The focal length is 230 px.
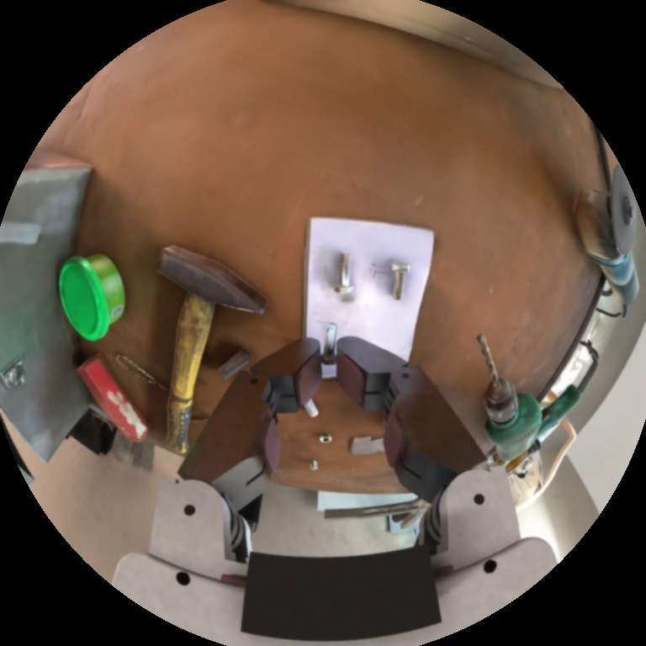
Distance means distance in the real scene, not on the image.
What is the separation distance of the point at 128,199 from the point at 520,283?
0.414 metres

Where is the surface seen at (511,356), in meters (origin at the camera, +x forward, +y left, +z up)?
(0.226, -0.241, -0.042)

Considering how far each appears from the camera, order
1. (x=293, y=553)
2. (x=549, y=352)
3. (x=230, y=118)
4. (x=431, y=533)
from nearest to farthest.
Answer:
(x=431, y=533) → (x=230, y=118) → (x=549, y=352) → (x=293, y=553)

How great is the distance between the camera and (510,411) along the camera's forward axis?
192 mm

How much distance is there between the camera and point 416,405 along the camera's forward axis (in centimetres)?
10.5

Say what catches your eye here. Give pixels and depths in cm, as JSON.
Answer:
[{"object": "green electric drill", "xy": [517, 431], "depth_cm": 20.5}, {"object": "silver bolt", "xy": [331, 327], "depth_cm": 16.7}, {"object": "yellow handled hammer", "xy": [204, 280], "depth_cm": 16.4}, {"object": "white plastic chair", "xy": [536, 470], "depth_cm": 88.3}, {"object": "metal bolt", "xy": [339, 288], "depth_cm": 17.7}, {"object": "red box", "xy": [113, 400], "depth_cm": 23.5}]

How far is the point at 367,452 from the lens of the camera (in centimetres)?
29.5

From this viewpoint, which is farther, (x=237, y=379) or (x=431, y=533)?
(x=237, y=379)

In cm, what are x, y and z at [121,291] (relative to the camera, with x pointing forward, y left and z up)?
(18.4, 21.9, 3.4)

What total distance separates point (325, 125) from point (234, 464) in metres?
0.219

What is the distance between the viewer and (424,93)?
112 mm

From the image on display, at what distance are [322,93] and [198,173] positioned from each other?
120 millimetres

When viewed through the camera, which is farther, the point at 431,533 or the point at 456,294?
the point at 456,294

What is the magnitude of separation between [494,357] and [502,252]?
0.128m

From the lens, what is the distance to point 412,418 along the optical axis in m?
0.098

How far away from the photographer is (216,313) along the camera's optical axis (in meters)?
0.203

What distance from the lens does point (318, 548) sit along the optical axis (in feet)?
2.161

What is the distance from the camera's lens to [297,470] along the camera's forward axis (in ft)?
1.070
